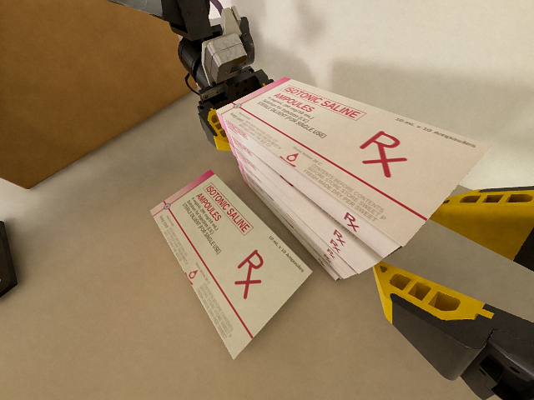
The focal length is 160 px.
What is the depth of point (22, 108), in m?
0.31
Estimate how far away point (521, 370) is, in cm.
6.3
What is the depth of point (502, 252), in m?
0.13
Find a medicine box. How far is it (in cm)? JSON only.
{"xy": [347, 258], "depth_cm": 14.4}
